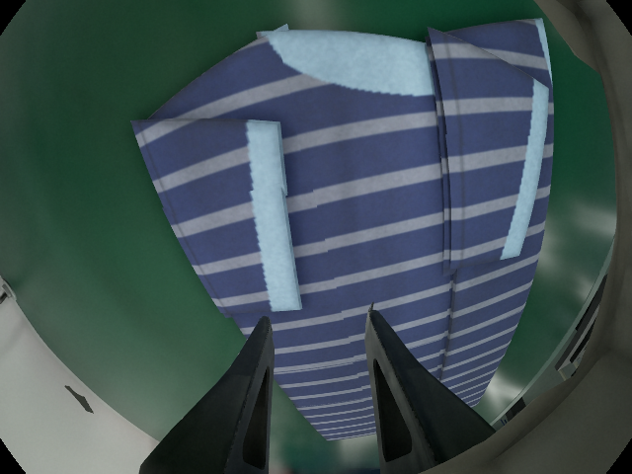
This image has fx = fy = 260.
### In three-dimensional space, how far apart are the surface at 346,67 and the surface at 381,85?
Close to 0.017 m.

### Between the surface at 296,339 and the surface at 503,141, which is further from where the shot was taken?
the surface at 296,339

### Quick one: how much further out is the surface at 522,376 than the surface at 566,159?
0.146 m behind.

